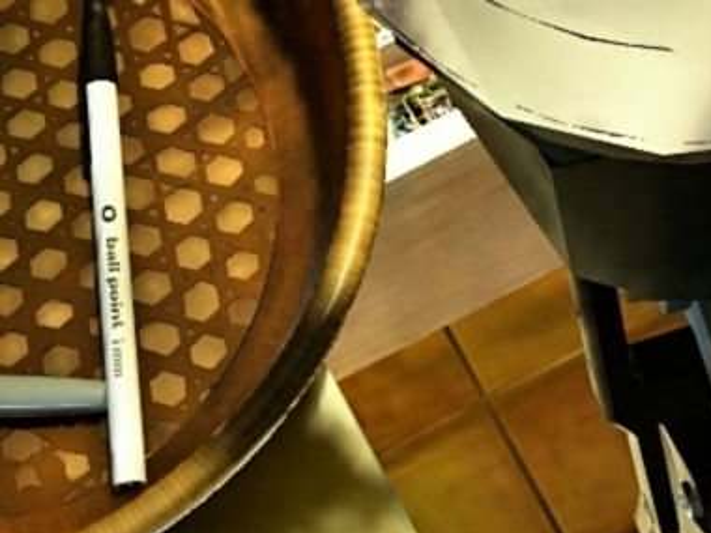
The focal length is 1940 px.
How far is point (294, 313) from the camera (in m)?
0.516
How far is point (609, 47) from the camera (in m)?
0.175
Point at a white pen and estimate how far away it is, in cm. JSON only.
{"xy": [92, 81], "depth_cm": 54.0}
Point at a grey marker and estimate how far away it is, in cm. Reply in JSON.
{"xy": [81, 389], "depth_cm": 50.9}
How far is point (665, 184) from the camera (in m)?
0.226
